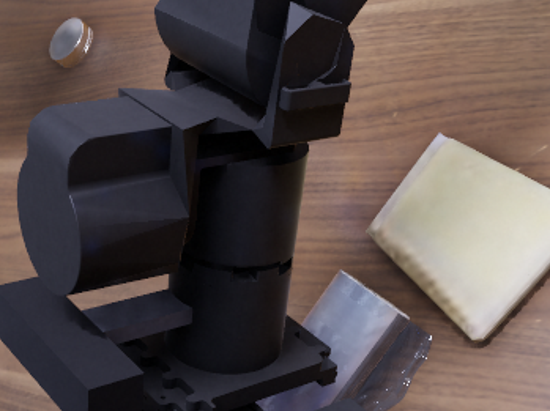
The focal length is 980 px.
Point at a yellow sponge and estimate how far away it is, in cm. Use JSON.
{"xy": [487, 235], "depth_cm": 50.8}
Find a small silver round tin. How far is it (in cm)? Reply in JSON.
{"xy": [74, 32], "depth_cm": 80.4}
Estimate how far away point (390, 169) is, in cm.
57.8
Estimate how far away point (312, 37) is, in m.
0.365
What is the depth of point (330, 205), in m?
0.597
